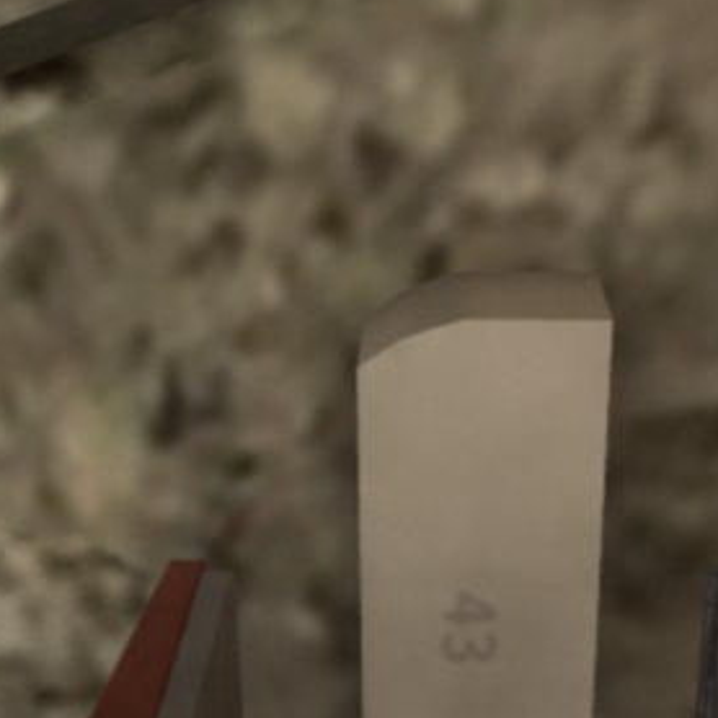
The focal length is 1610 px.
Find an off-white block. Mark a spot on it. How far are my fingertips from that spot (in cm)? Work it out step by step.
Where the fingertips would meet: at (470, 646), depth ≈ 16.7 cm
Off-white block: at (528, 404), depth ≈ 15.8 cm
Ahead = object depth - fingertip depth = 15.8 - 16.7 = -0.9 cm
Right of the fingertips ≈ 0.6 cm
Down from the fingertips ≈ -2.4 cm
Distance = √(ahead² + right² + down²) = √((-0.9)² + 0.6² + (-2.4)²) = 2.6 cm
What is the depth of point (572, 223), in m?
0.170
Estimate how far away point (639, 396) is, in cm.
17.7
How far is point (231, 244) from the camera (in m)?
0.171
